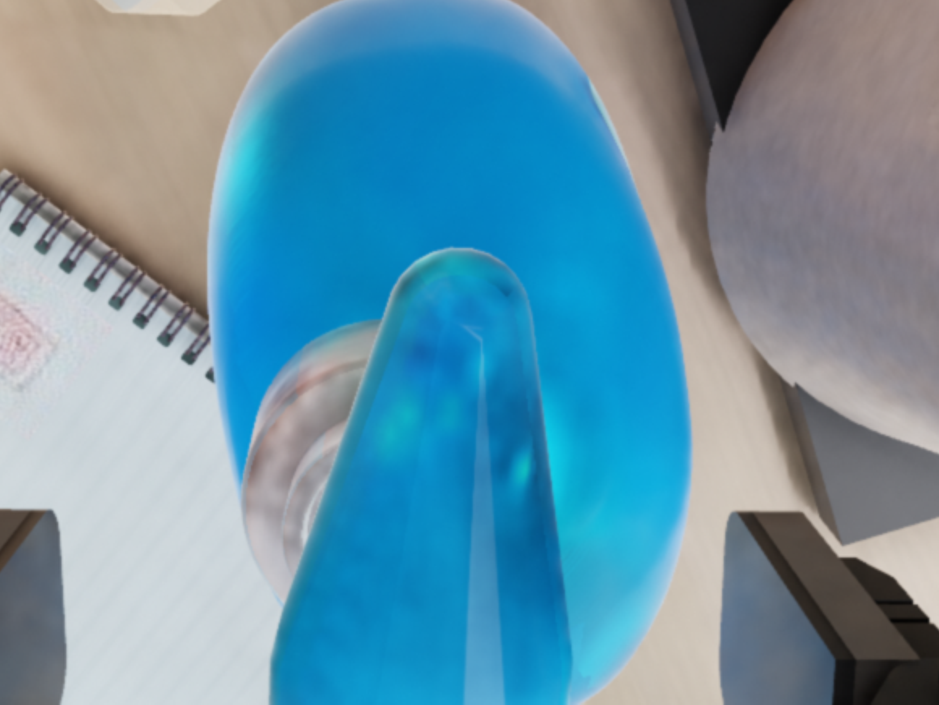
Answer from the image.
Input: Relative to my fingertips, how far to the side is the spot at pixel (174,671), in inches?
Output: 3in to the left
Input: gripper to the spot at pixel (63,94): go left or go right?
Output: left
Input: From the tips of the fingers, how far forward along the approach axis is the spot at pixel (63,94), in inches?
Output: 10in
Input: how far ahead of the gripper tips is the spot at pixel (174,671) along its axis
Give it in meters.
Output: 0.25m
